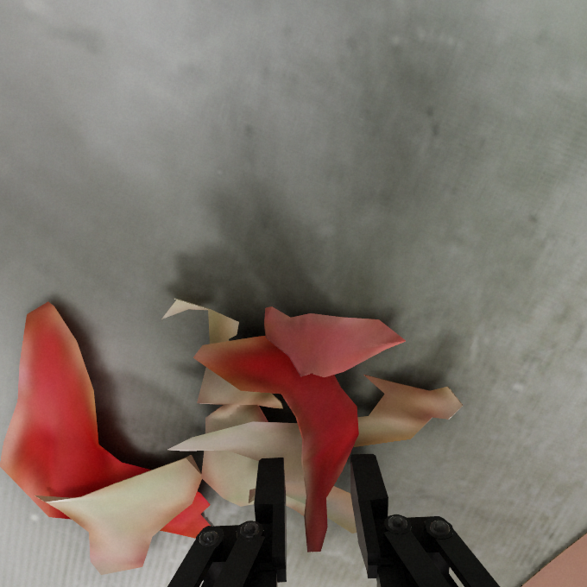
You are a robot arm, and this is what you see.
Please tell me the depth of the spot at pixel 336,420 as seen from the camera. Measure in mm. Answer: 183 millimetres from the camera.
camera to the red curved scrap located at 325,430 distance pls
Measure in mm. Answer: The depth is 179 millimetres.
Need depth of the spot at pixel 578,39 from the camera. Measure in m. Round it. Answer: That's 0.16 metres.
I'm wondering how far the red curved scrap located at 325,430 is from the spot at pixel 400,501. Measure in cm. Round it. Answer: About 5 centimetres.
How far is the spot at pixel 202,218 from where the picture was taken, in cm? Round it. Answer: About 17 centimetres from the camera.
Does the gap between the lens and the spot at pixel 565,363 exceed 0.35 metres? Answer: nope
